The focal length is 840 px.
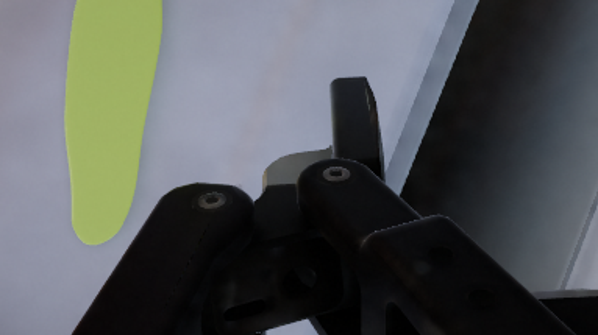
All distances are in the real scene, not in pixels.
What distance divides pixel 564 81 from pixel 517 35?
147 millimetres

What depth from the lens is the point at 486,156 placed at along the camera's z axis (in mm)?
441

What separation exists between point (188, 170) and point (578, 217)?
12.5cm

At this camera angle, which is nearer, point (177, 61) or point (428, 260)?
point (428, 260)

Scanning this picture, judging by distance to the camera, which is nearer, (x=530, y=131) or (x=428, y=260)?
(x=428, y=260)

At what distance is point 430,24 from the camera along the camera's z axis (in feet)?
0.776

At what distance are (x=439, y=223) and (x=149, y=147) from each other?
0.483ft

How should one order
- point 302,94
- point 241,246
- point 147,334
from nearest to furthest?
1. point 147,334
2. point 241,246
3. point 302,94

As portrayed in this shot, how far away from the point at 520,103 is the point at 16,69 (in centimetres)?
25.5

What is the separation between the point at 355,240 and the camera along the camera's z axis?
0.110 metres

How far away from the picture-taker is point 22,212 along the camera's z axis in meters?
0.237

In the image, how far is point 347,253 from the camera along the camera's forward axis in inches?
4.38

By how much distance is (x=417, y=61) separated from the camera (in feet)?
0.776

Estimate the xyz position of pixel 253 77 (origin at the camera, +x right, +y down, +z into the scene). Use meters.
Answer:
(-0.013, -0.026, 0.239)

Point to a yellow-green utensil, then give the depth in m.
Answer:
(97, 94), 0.236 m

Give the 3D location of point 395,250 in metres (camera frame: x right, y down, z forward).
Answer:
(0.012, 0.010, 0.100)

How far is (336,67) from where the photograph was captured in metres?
0.236

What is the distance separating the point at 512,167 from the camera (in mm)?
376
